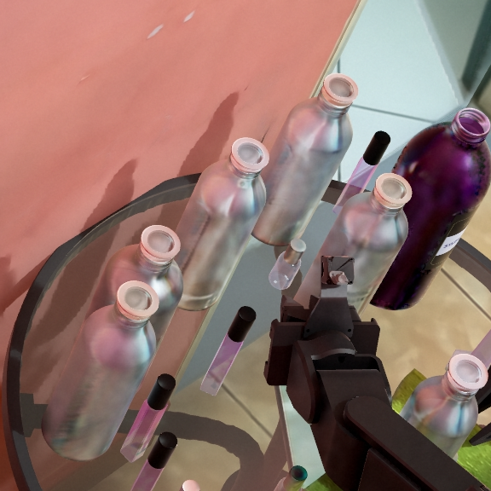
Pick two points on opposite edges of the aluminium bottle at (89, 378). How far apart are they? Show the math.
True span ≈ 6.7 cm
Edges: (64, 366), (132, 399)
Span in pixels = sqrt((132 - 64)^2 + (399 - 366)^2) = 76 px
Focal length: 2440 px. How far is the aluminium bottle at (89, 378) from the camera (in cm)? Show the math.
Depth = focal length * true span / span in pixels = 2440 * 6.7 / 76 = 215.1 cm
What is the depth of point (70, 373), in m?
2.159
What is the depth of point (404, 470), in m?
2.083
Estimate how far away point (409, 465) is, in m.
2.080
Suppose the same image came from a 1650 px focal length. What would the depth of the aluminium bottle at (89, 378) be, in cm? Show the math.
Depth = focal length * true span / span in pixels = 1650 * 6.7 / 76 = 145.5 cm
